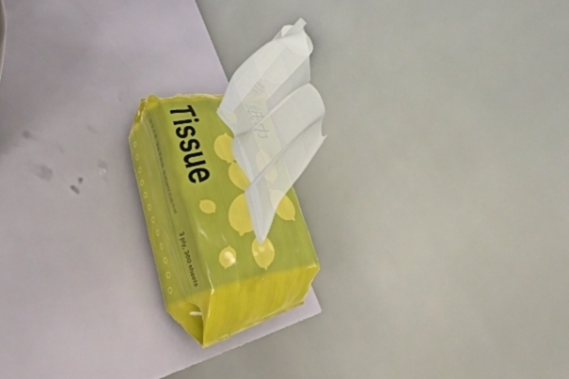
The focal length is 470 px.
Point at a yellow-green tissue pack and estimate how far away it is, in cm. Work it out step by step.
Pixel: (205, 237)
Endpoints: (180, 95), (255, 325)
Apparent size = √((255 − 180)² + (325 − 95)²) = 242 px
Real size ≈ 17.9 cm
Distance from the camera = focal length × real size / apparent size = 470 × 17.9 / 242 = 34.8 cm
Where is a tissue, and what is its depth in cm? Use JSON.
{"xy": [284, 94], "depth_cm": 32.0}
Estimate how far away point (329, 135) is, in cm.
40.4
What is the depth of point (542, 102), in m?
0.269
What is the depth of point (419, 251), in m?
0.345
